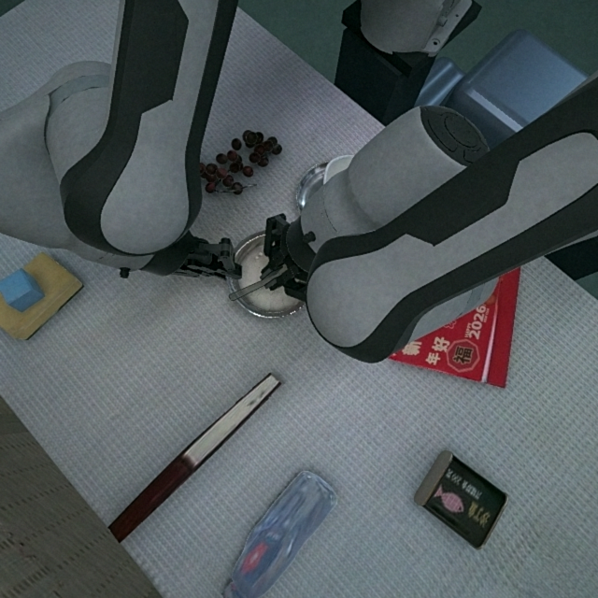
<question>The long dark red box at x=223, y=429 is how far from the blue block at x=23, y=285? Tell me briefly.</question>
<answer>~33.4 cm</answer>
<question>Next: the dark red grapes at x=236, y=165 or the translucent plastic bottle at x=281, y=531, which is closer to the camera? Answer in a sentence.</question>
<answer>The translucent plastic bottle is the nearer one.</answer>
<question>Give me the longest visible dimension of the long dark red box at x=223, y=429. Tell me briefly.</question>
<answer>Roughly 28.9 cm.</answer>
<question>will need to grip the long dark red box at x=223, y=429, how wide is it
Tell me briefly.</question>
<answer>3.3 cm</answer>
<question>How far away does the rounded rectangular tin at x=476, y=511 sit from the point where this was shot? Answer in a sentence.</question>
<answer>I'd say 53.8 cm.</answer>
